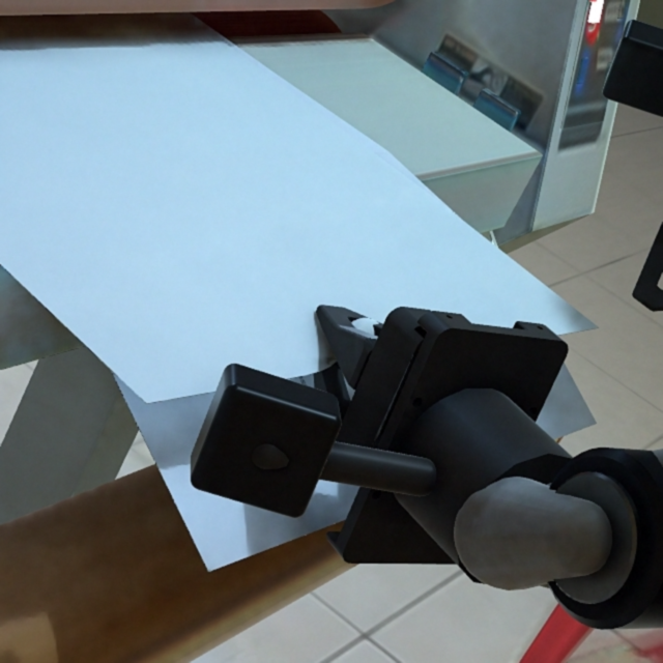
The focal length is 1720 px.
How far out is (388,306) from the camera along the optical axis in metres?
0.76

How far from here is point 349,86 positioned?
103.4 centimetres

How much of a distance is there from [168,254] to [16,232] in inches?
2.74

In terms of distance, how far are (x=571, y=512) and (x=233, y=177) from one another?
31.8 cm

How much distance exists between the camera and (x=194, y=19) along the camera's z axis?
39.50 inches

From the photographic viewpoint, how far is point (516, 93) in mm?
1107

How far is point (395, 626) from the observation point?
2.17 meters

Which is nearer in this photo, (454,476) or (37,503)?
(454,476)

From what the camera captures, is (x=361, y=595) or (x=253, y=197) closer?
(x=253, y=197)

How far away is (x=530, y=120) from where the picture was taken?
1.10 meters

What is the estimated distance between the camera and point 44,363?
4.494 feet

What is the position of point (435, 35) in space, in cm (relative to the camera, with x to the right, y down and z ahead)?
(6.8, -19.4, 112.9)

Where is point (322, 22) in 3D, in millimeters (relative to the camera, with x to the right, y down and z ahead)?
(-6, -205, 1141)

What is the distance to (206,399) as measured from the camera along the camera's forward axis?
67.0cm

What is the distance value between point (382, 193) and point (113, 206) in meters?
0.20

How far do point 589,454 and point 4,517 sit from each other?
0.94 metres

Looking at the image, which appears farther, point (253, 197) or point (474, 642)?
point (474, 642)

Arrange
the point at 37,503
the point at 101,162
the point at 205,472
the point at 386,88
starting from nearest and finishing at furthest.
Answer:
1. the point at 205,472
2. the point at 101,162
3. the point at 386,88
4. the point at 37,503

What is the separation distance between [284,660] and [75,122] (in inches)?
51.82

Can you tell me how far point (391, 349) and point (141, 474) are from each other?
0.18 meters

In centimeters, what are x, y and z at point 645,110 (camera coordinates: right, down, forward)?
(17.1, -12.0, 93.5)

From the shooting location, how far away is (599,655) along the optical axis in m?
2.33

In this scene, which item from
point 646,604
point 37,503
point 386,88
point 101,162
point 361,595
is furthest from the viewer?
point 361,595
